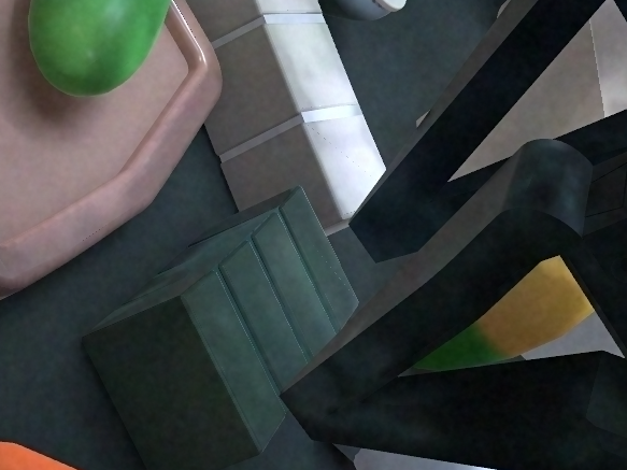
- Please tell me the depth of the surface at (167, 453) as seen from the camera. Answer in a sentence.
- Its depth is about 39.9 cm.
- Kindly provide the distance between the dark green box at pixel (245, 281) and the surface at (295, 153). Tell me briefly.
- Close to 7.6 cm.
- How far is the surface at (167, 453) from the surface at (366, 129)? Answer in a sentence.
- My estimate is 14.9 cm.
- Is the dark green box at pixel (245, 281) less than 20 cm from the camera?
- No.
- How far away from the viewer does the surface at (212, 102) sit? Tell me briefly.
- Depth: 47.5 cm.
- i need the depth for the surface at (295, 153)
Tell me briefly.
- 48.1 cm from the camera.
